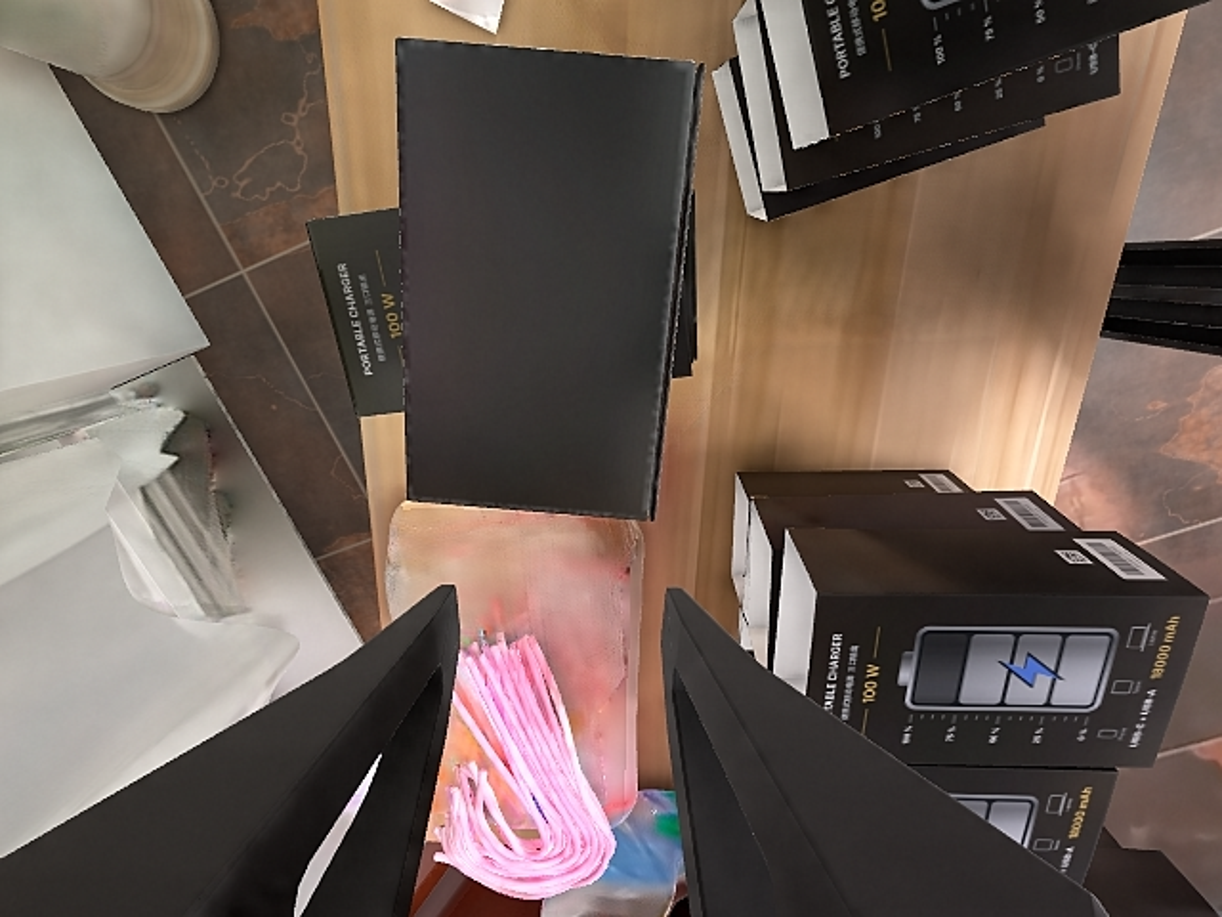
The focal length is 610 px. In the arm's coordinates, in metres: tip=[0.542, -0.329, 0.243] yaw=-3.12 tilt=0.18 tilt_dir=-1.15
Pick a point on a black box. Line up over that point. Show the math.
Black box: at (503, 169)
Spot straight below the gripper: (611, 355)
Gap right in the image ≈ -0.017 m
Gap up in the image ≈ 0.081 m
Image right, in the arm's axes = (cos(yaw), sin(yaw)) = (cos(-3.12), sin(-3.12)) = (-1.000, -0.022)
Image up, in the arm's axes = (-sin(yaw), cos(yaw)) = (0.022, -1.000)
Move = gap right · image right + gap up · image up = -0.017 · (-1.000, -0.022) + 0.081 · (0.022, -1.000) = (0.019, -0.081) m
Target = tip + move = (0.542, -0.329) + (0.019, -0.081) = (0.561, -0.410) m
Distance to move = √(0.019² + (-0.081)²) = 0.083 m
Lined up to begin with (within 0.02 m)? 0.083 ≥ 0.02, so no
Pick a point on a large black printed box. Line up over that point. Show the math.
Large black printed box: at (1104, 633)
Spot straight below the gripper: (611, 355)
Gap right in the image ≈ 0.241 m
Gap up in the image ≈ -0.093 m
Image right, in the arm's axes = (cos(yaw), sin(yaw)) = (cos(-3.12), sin(-3.12)) = (-1.000, -0.022)
Image up, in the arm's axes = (-sin(yaw), cos(yaw)) = (0.022, -1.000)
Move = gap right · image right + gap up · image up = 0.241 · (-1.000, -0.022) + (-0.093) · (0.022, -1.000) = (-0.243, 0.088) m
Target = tip + move = (0.542, -0.329) + (-0.243, 0.088) = (0.299, -0.241) m
Distance to move = √((-0.243)² + 0.088²) = 0.258 m
Lined up to begin with (within 0.02 m)? 0.258 ≥ 0.02, so no
